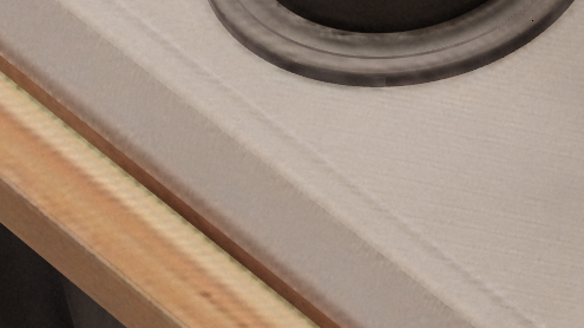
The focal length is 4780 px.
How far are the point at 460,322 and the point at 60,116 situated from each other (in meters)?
0.07

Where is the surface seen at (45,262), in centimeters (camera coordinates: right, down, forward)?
(-3.6, 1.4, 70.3)

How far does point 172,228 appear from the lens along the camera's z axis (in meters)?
0.58

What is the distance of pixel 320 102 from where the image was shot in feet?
1.87

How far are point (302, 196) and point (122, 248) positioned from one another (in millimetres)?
27

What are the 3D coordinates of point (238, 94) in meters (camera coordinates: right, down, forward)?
(-0.006, -0.008, 0.574)

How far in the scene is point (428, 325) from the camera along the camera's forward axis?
0.55 metres

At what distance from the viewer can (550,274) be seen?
0.55 meters

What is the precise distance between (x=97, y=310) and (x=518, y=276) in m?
0.16

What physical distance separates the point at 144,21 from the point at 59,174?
0.84 inches

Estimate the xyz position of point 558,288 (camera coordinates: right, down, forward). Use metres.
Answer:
(0.030, 0.014, 0.547)

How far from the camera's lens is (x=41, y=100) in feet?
1.95

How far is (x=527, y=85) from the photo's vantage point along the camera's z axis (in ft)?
1.86

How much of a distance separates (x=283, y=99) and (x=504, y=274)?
0.04 metres

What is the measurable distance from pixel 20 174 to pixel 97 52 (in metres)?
0.02

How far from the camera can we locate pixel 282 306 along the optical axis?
22.31 inches

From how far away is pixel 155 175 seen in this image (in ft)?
1.89

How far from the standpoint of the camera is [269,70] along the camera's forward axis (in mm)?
576
